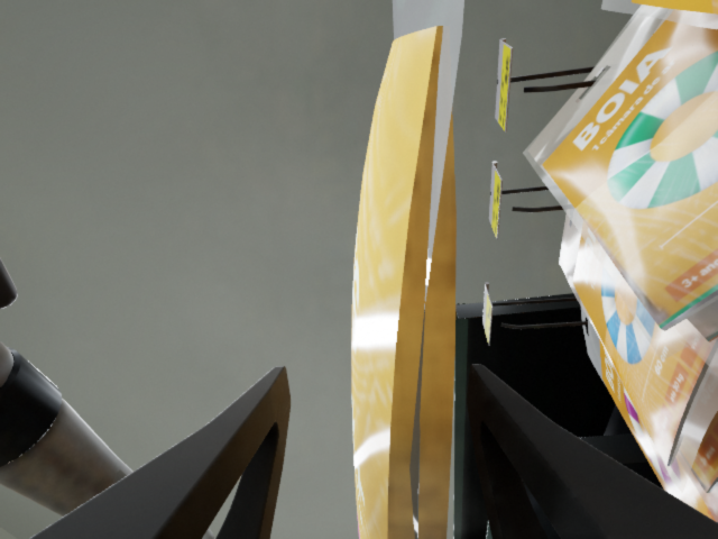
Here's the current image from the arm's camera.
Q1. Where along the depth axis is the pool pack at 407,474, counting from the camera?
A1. Measured from the camera, the pool pack at 407,474 is 7.7 cm away.

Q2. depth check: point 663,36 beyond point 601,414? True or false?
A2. False

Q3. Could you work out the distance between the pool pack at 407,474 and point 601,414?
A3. The straight-line distance between the pool pack at 407,474 and point 601,414 is 131.9 cm.

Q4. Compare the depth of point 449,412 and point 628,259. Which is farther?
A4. Comparing how far point 449,412 and point 628,259 are from the camera, the farther is point 628,259.

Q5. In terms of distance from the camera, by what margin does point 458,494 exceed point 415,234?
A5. Behind point 415,234, at a greater camera distance, sits point 458,494, by 136.7 cm.

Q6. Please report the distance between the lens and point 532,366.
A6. Seen from the camera, point 532,366 lies at a depth of 103.0 cm.

